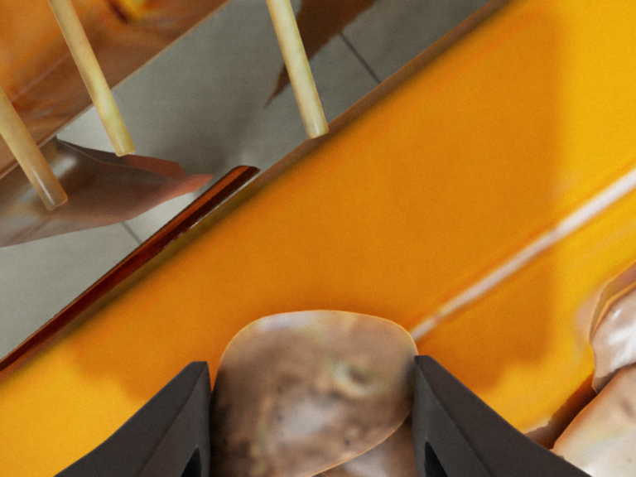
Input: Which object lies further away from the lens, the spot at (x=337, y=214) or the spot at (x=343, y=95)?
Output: I think the spot at (x=343, y=95).
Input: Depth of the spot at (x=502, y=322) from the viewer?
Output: Maybe 14.3 centimetres.
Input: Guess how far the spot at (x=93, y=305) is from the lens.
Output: 14.3 centimetres or so.
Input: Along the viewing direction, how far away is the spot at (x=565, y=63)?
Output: It's about 13.5 centimetres away.
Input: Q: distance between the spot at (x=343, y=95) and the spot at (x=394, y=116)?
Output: 72.9 centimetres
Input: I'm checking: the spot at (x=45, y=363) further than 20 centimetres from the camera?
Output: No.
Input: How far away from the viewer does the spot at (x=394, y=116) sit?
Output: It's 13.6 centimetres away.
